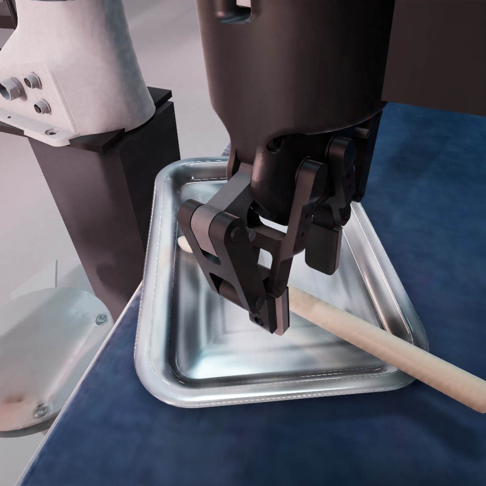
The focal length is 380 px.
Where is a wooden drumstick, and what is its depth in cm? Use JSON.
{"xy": [460, 380], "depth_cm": 20.3}
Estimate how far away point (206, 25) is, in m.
0.128
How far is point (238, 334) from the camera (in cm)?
26.2
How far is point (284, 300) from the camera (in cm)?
19.9
